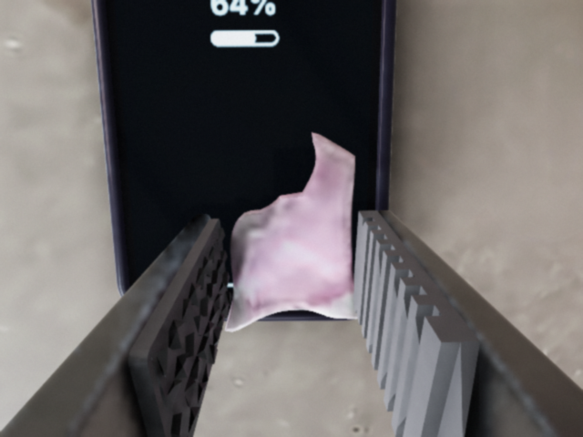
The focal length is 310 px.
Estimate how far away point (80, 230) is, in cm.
10.3
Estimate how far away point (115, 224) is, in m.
0.091
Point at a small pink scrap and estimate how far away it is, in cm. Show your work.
Pixel: (272, 252)
Edge pixels: (232, 232), (351, 231)
Apparent size = sqrt((351 - 232)**2 + (232 - 231)**2) = 119 px
Actual size ~ 2.6 cm
Distance from the camera = focal length * actual size / apparent size = 310 * 2.6 / 119 = 6.8 cm
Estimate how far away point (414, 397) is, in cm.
3.8
